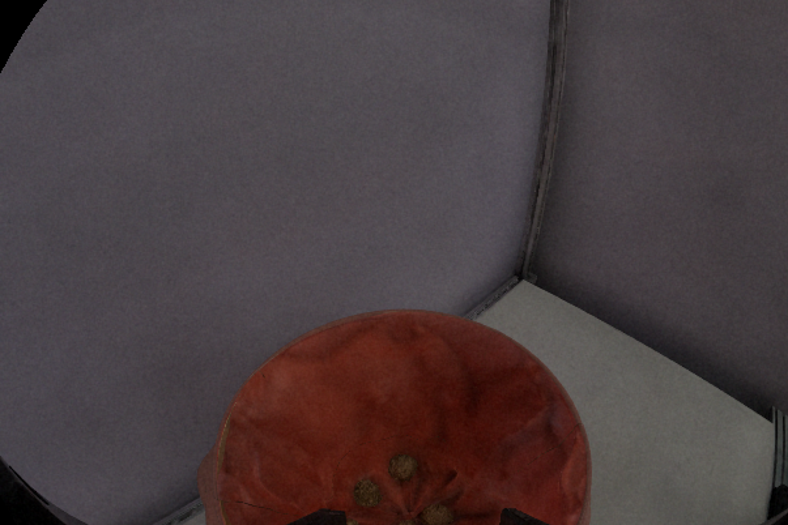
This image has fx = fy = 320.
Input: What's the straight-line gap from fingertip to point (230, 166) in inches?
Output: roughly 10.6 inches
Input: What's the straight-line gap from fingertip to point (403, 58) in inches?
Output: roughly 14.8 inches
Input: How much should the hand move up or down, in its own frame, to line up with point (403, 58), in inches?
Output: 10.2 inches up
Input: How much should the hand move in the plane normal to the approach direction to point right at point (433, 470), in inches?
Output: 0.8 inches right and 8.4 inches down
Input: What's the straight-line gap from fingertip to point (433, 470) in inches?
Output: roughly 11.8 inches
